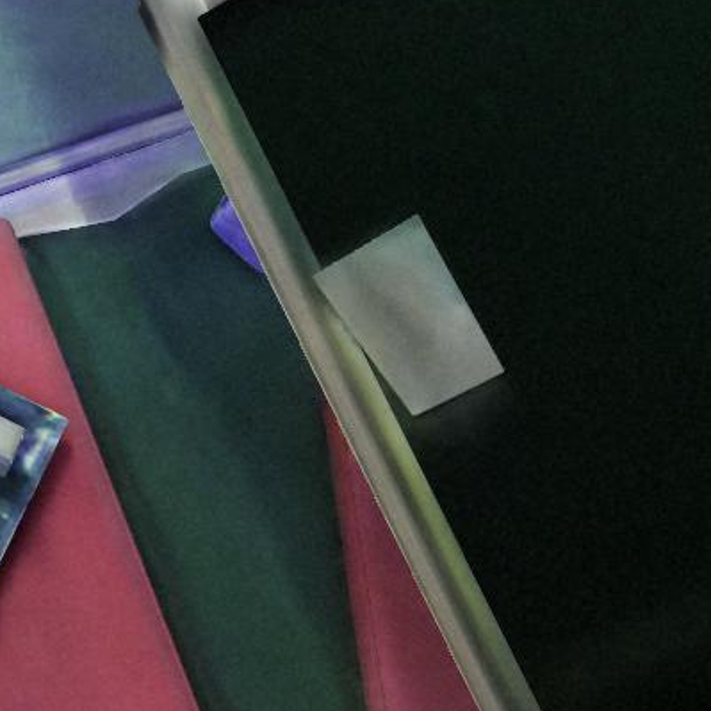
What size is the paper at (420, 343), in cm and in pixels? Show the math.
Physical span ≈ 8.0 cm
Edges: (364, 246), (451, 397)
Span in the image = √((451 - 364)² + (397 - 246)²) = 174 px
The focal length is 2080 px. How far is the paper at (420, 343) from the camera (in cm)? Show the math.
Distance from the camera = focal length · physical span / span in the image = 2080 · 8.0 / 174 = 95.6 cm
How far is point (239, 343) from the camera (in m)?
1.25
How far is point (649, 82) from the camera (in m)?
1.01
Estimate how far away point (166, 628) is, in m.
1.16
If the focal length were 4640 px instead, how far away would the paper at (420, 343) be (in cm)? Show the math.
Distance from the camera = focal length · physical span / span in the image = 4640 · 8.0 / 174 = 213.3 cm
